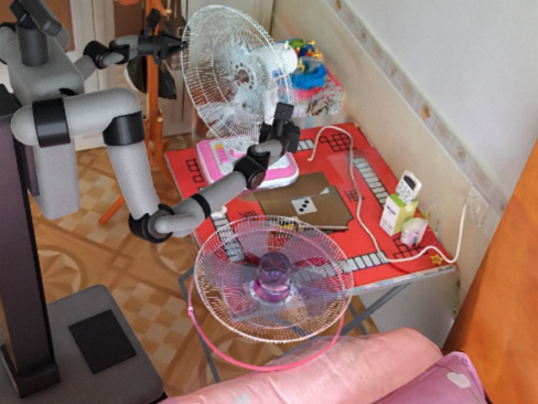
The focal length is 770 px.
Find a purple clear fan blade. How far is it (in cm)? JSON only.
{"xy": [315, 297], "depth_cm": 205.4}
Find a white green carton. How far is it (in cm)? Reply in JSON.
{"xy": [389, 216], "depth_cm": 224.6}
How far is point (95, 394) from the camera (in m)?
2.30
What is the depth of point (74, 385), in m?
2.31
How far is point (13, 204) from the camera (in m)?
1.78
